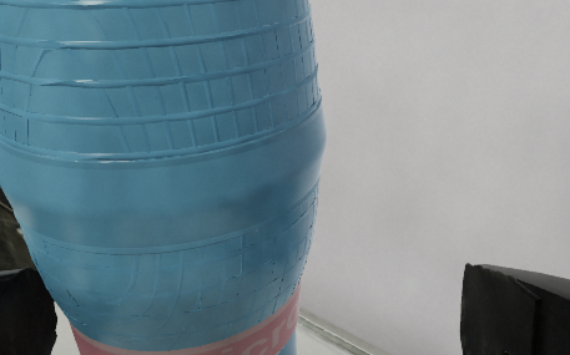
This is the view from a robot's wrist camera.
> how far between the surface at x=230, y=172 and the blue microphone near x=212, y=204
Give it in cm.
0.4
> Please tell me the depth of the surface at x=303, y=80 as seen from the camera. Give it in cm.
7.5
> Distance, the surface at x=212, y=238 to the surface at x=504, y=338? Give it in cm.
4.0
> Would you say the blue microphone near x=212, y=204 lies more than 5 cm from where the camera is? Return a boolean.
True
> Report the depth value at the surface at x=212, y=238. Give it in cm.
7.2
> Estimate the camera's range to the surface at x=165, y=113. Give it in cm.
6.5
